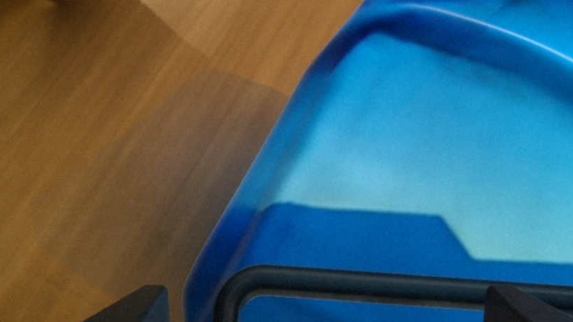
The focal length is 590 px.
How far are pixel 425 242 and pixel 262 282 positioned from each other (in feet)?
0.642

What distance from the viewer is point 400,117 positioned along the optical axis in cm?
39.4

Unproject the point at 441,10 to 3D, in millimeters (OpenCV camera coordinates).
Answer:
(112, -109, 425)

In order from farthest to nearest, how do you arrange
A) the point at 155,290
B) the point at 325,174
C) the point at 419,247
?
the point at 325,174, the point at 419,247, the point at 155,290

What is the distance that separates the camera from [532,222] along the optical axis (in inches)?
14.16

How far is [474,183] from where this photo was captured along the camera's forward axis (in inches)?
14.65

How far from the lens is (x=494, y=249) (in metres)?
0.352

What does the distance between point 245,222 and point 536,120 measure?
0.671ft

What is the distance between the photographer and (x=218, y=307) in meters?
0.177

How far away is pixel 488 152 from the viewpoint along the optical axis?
1.252 ft

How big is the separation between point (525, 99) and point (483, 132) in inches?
1.59

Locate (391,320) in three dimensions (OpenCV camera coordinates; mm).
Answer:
(59, 90, 335)

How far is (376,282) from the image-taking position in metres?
0.180

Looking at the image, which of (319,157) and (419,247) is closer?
(419,247)

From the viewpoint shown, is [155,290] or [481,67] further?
[481,67]

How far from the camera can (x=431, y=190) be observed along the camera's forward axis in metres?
0.370

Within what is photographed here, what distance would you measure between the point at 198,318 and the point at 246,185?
96mm

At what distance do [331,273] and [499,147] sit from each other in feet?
0.790

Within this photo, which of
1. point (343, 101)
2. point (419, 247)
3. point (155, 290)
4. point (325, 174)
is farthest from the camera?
point (343, 101)

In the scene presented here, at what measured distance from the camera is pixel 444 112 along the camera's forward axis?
0.395 m

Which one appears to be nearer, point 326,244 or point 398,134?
point 326,244

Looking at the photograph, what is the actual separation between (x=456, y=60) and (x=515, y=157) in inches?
3.14

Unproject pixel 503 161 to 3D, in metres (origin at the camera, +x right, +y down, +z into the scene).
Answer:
(0.140, 0.000, 0.378)
